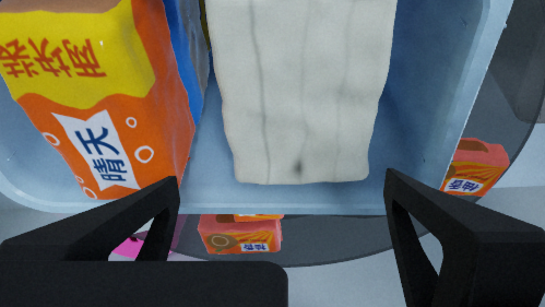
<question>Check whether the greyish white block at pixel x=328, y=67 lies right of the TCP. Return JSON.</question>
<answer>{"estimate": true}</answer>
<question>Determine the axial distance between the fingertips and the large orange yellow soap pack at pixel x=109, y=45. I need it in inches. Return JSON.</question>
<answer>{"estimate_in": 1.1}</answer>
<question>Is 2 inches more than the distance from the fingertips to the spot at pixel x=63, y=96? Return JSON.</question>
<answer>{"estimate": false}</answer>
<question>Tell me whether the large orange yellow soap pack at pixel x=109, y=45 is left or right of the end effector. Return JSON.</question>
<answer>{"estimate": "left"}</answer>
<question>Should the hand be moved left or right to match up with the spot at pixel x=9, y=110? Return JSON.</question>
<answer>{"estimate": "left"}</answer>
